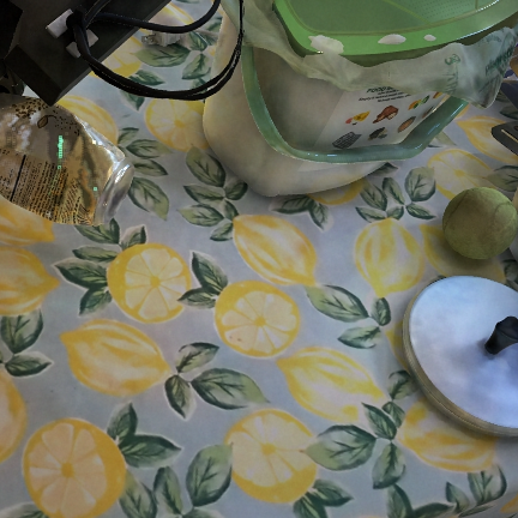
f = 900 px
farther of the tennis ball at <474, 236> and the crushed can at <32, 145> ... the tennis ball
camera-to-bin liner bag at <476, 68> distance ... 72.0 cm
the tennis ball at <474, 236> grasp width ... 6.5 cm
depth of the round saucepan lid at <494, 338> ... 74.7 cm
